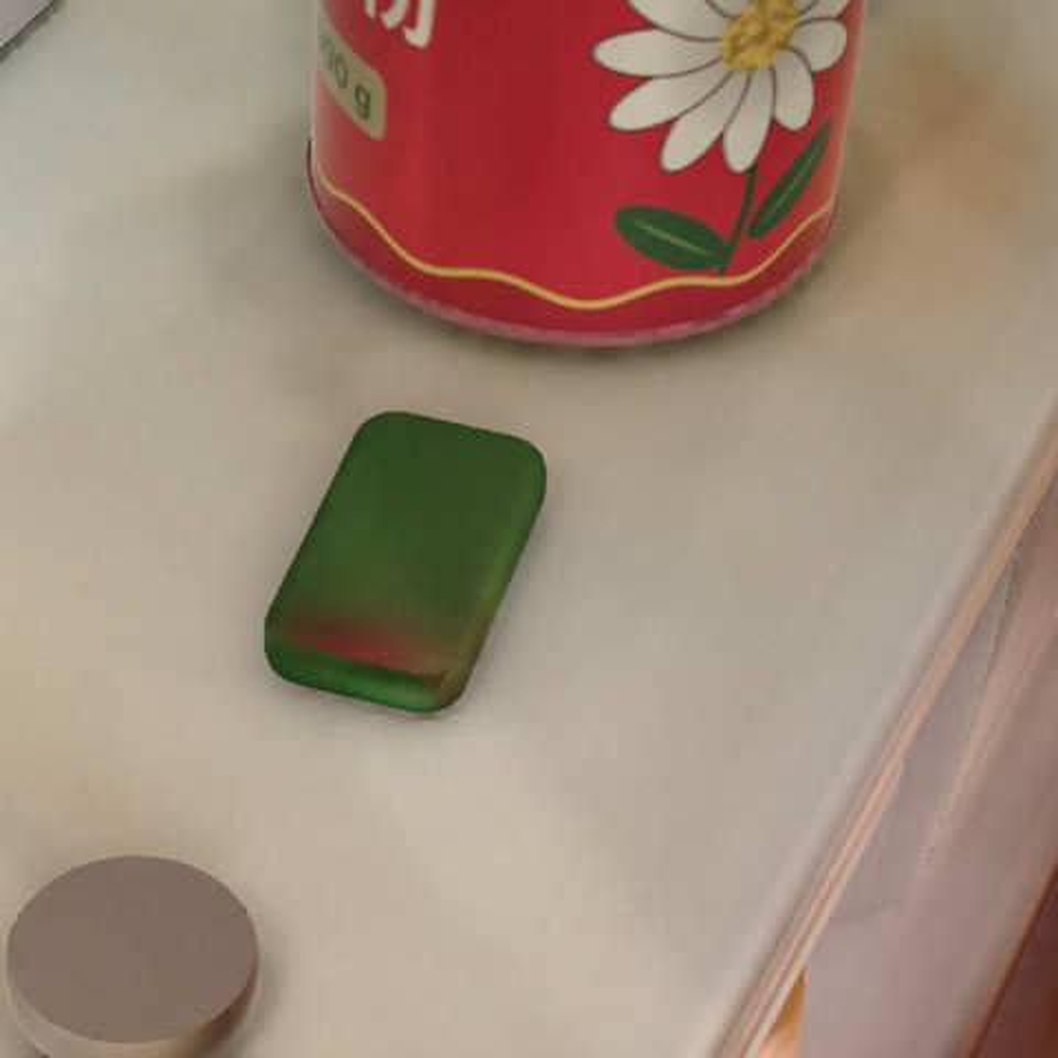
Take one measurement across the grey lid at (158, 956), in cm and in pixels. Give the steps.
Physical size ≈ 4.7 cm
Edges: (4, 956), (259, 956)
Size in pixels = 259 − 4 = 255 px
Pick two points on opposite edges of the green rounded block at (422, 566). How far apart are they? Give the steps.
Physical size ≈ 4.4 cm
Edges: (313, 521), (502, 600)
Size in pixels = √((502 − 313)² + (600 − 521)²) = 205 px
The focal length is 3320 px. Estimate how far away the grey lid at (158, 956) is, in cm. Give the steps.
Distance = focal length × physical size ÷ size in pixels = 3320 × 4.7 ÷ 255 = 61.2 cm
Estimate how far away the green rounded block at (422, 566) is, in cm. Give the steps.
Distance = focal length × physical size ÷ size in pixels = 3320 × 4.4 ÷ 205 = 71.3 cm
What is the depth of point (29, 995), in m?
0.611
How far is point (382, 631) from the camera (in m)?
0.683
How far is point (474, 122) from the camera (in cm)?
73.6
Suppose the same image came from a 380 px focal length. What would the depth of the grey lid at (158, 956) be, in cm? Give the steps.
Distance = focal length × physical size ÷ size in pixels = 380 × 4.7 ÷ 255 = 7.0 cm
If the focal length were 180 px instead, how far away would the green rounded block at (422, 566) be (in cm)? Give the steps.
Distance = focal length × physical size ÷ size in pixels = 180 × 4.4 ÷ 205 = 3.9 cm
